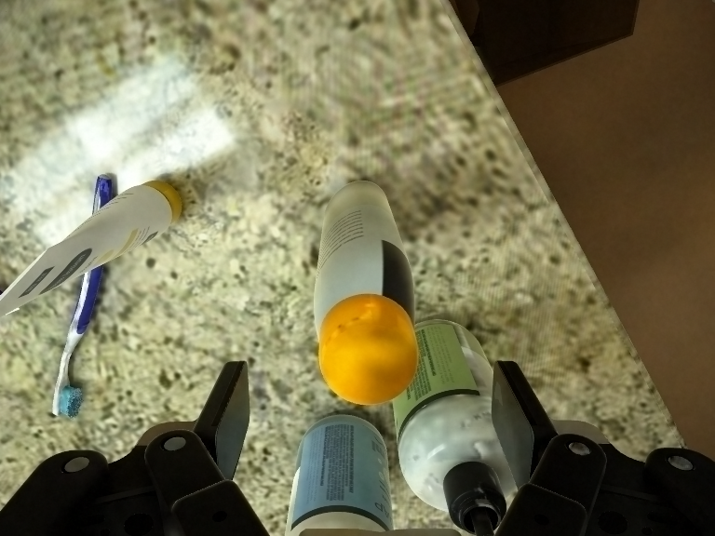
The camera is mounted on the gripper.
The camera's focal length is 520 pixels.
- camera distance: the toothbrush @ (89, 282) less than the orange-capped bottle @ (363, 240)? (Y/N)
- N
- How far is the surface at (708, 511) from where the picture was taken in centimeters?
- 9.6 centimetres
- Compute the depth of the surface at (383, 309) in camera coordinates. (Unit: centimeters)
- 17.3 centimetres
- Give the depth of the surface at (560, 514) relative to the camera. (Unit: centimeters)
- 9.1 centimetres
- Tell me the distance from the camera to the surface at (319, 516). (Unit: centimeters)
- 30.0 centimetres
- Tell me the distance from the viewpoint to the surface at (70, 474). (Unit: centimeters)
- 10.6 centimetres
